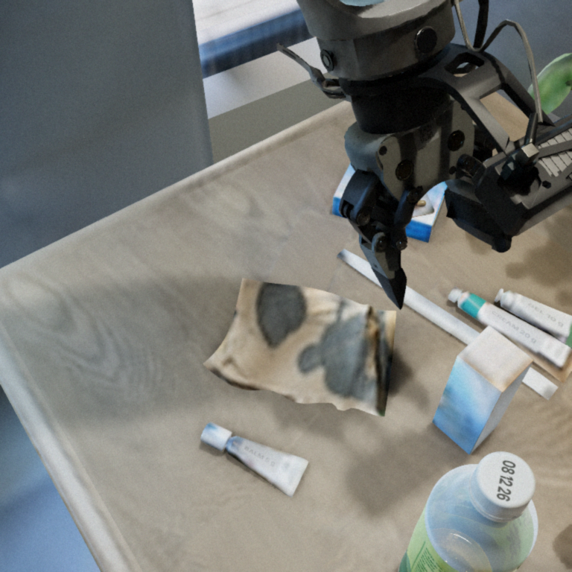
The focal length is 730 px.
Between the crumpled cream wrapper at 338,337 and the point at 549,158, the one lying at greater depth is the crumpled cream wrapper at 338,337.
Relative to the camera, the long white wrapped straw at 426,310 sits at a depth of 69.0cm.
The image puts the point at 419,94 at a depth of 40.6cm.
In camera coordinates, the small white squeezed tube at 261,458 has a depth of 60.1cm.
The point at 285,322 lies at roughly 65.7cm from the camera.
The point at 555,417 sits 62.9cm from the camera.
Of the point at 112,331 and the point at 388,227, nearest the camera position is the point at 388,227.
